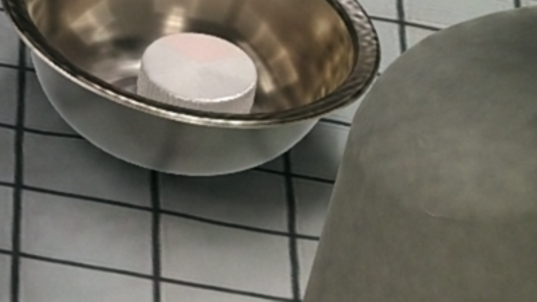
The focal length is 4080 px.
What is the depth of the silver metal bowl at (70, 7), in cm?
139.6
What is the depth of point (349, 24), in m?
1.430
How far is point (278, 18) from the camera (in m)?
1.459
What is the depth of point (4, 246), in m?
1.352
